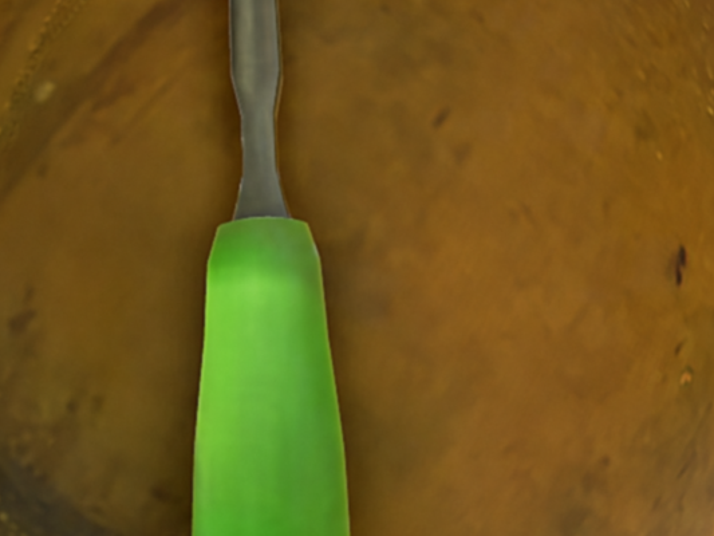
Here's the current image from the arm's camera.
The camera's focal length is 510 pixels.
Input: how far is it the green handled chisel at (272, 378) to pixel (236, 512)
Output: As the crow flies, the green handled chisel at (272, 378) to pixel (236, 512) is 0.9 in.
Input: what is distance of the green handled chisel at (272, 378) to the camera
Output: The distance from the camera to the green handled chisel at (272, 378) comes out to 3.0 in.
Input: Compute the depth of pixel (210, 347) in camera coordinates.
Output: In this image, the depth of pixel (210, 347) is roughly 3.2 in.
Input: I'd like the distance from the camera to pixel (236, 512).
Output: Judging by eye, pixel (236, 512) is 2.9 in from the camera.
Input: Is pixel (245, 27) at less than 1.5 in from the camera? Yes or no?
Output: no
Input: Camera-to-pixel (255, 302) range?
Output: Along the camera's viewing axis, pixel (255, 302) is 3.1 in out.
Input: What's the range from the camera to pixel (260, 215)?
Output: The camera is separated from pixel (260, 215) by 3.4 in.
